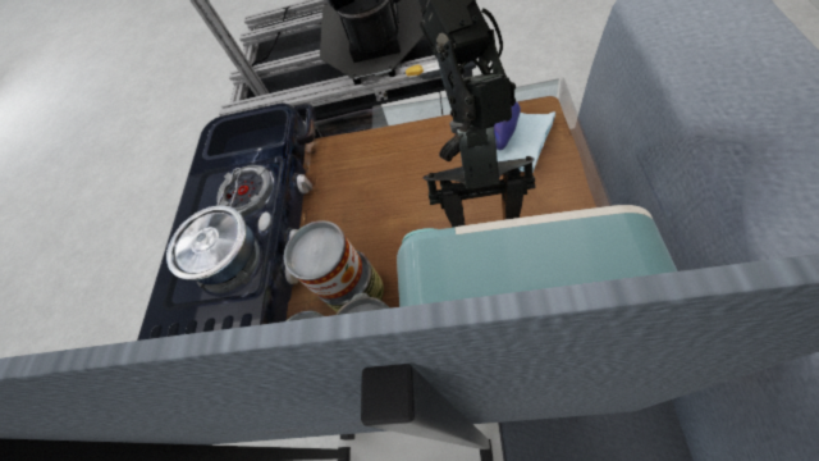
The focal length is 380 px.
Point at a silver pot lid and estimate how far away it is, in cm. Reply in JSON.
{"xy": [209, 237], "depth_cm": 46.1}
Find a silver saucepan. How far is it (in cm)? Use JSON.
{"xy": [230, 268], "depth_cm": 44.9}
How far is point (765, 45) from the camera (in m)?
0.399
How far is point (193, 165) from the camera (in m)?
0.598
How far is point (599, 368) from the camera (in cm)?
19.3
